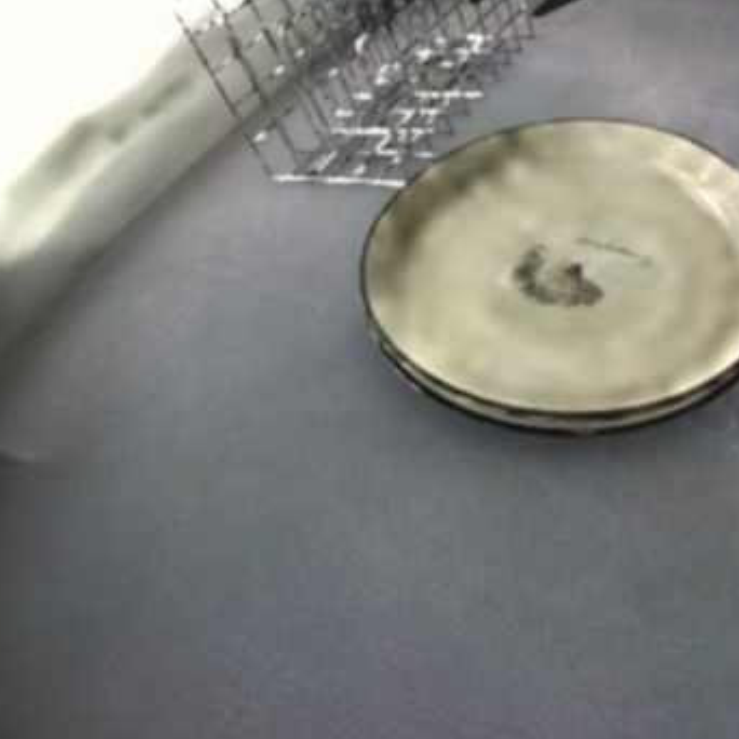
Taking depth into account, what's the distance between the spot at pixel (x=573, y=310) and the cream plate at (x=586, y=249)?
[A] 19 millimetres
[B] 5 millimetres
[C] 36 millimetres
[D] 10 millimetres
[C] 36 millimetres
As seen in the photo, which lies farther from the camera: the spot at pixel (x=72, y=603) or the spot at pixel (x=651, y=472)?
[A] the spot at pixel (x=72, y=603)
[B] the spot at pixel (x=651, y=472)
[A] the spot at pixel (x=72, y=603)
Which would the camera see as farther away: the spot at pixel (x=640, y=256) or the spot at pixel (x=513, y=223)?
[A] the spot at pixel (x=513, y=223)
[B] the spot at pixel (x=640, y=256)
[A] the spot at pixel (x=513, y=223)
What is the depth value of the cream plate at (x=586, y=249)?
[A] 167 millimetres
[B] 331 millimetres
[C] 235 millimetres
[C] 235 millimetres
distance from camera to the spot at pixel (x=573, y=310)?
[A] 103 millimetres
[B] 218 millimetres
[C] 150 millimetres
[D] 317 millimetres
[B] 218 millimetres
Please tell me the depth of the spot at pixel (x=180, y=670) as seen from the camera.
[A] 189 millimetres
[B] 385 millimetres
[A] 189 millimetres
How far is it from the spot at pixel (x=513, y=223) over to the spot at pixel (x=72, y=603)?
[A] 477 millimetres
[B] 275 millimetres
[B] 275 millimetres
The spot at pixel (x=640, y=256) is how far from the spot at pixel (x=651, y=472)?
[A] 95 millimetres
[B] 143 millimetres
[A] 95 millimetres
